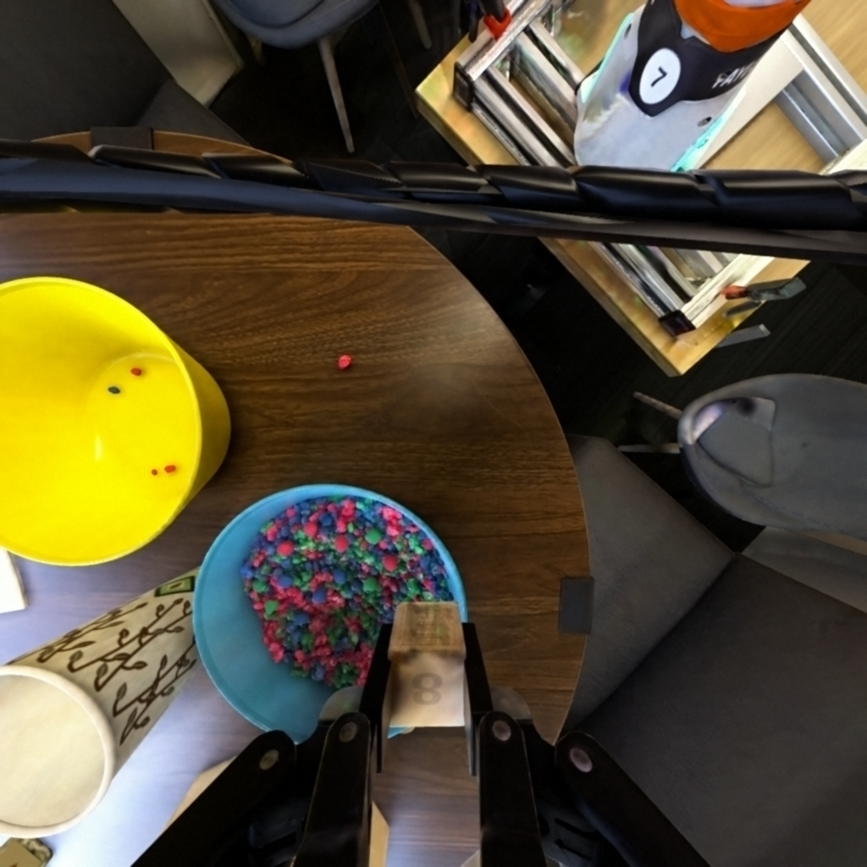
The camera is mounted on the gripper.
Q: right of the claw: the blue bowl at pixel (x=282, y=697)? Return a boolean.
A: false
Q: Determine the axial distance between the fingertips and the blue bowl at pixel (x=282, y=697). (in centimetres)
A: 6.7 centimetres
